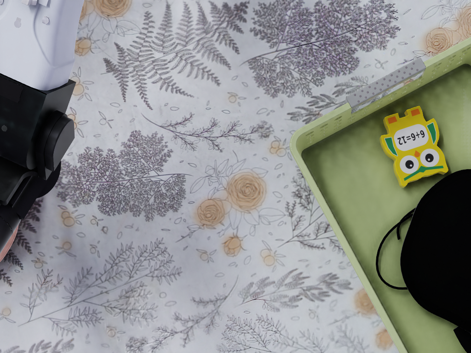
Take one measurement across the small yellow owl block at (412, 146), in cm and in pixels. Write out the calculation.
True span ≈ 6.1 cm
Edge pixels: (403, 117), (422, 177)
Span in the image = √((422 - 403)² + (177 - 117)²) = 63 px
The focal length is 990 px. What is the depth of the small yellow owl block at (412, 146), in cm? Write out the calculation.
Depth = focal length × true span / span in the image = 990 × 6.1 / 63 = 95.9 cm
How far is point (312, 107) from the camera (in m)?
0.981
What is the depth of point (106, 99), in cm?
99.4
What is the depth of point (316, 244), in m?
0.969
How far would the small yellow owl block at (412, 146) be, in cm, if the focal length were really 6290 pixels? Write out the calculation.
Depth = focal length × true span / span in the image = 6290 × 6.1 / 63 = 609.0 cm
